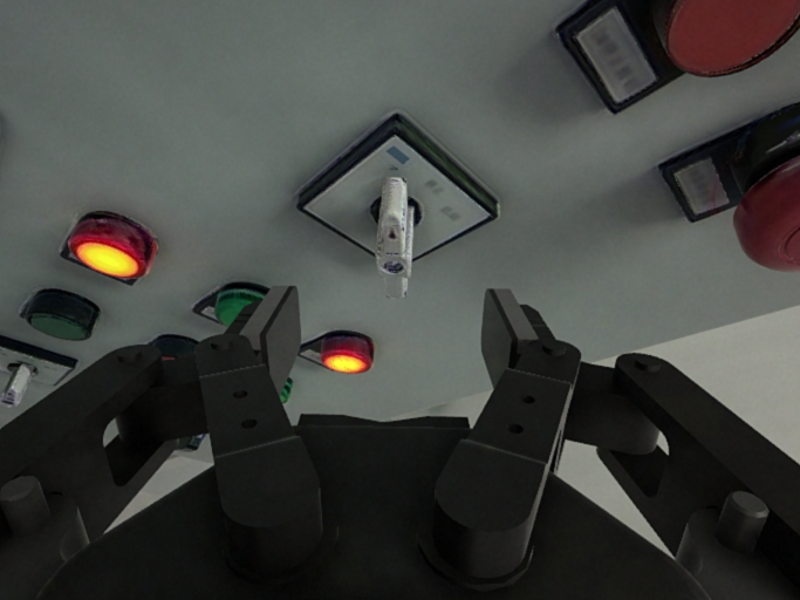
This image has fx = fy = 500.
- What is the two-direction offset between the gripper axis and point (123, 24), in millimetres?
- You'd go 70 mm left and 81 mm up.
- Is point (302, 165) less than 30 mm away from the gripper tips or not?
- no
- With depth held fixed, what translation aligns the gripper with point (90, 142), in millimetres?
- 101 mm left and 49 mm up should do it.
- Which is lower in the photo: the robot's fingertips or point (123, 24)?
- In the photo, the robot's fingertips appear lower than point (123, 24).
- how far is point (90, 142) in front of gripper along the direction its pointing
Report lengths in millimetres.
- 32 mm from the fingertips.
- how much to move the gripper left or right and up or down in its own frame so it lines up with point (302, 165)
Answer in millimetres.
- The alignment correction needed for point (302, 165) in the tool frame is 30 mm left and 42 mm up.
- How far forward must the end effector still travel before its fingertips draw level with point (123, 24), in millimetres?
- 7 mm or so.
